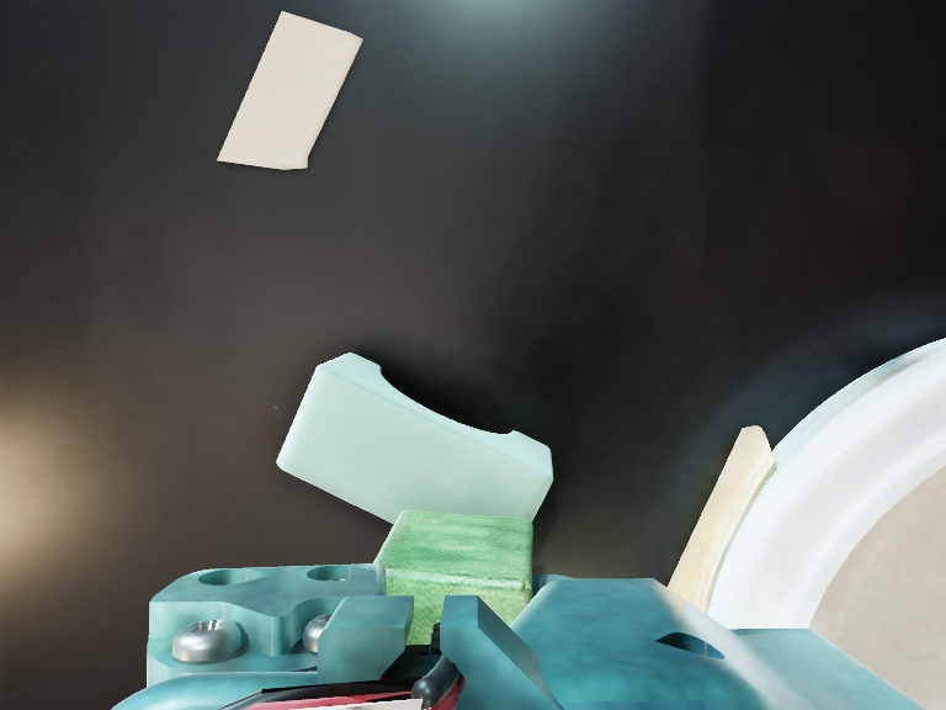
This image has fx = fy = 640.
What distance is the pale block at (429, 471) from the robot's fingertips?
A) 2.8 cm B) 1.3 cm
A
